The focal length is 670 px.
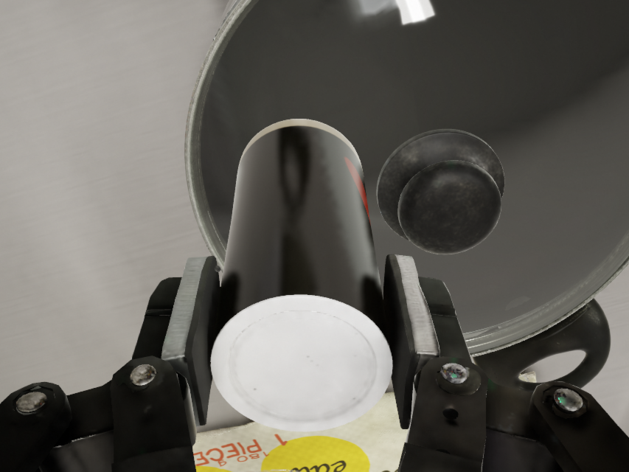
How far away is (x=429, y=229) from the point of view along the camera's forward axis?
29.0 centimetres

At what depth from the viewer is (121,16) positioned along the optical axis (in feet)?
1.29

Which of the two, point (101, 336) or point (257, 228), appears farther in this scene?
point (101, 336)

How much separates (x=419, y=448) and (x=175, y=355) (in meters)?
0.05

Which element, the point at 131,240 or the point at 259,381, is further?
the point at 131,240

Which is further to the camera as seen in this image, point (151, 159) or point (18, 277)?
point (18, 277)

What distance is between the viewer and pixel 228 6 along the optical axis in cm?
33.4

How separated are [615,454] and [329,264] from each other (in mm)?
67

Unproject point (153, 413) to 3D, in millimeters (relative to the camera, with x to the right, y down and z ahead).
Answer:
(-28, 31, 115)

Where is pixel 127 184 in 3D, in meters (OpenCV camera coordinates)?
(-0.128, -0.035, 0.453)

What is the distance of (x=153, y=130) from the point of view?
0.43 meters

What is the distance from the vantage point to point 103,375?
54.8 cm

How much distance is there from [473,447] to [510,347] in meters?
0.31

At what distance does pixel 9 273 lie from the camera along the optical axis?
0.49 m

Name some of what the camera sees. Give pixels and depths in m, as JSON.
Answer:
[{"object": "black spice jar", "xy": [296, 233], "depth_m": 0.155}]

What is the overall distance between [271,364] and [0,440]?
56mm

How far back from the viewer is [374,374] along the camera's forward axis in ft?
0.49

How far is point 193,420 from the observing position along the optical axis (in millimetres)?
131
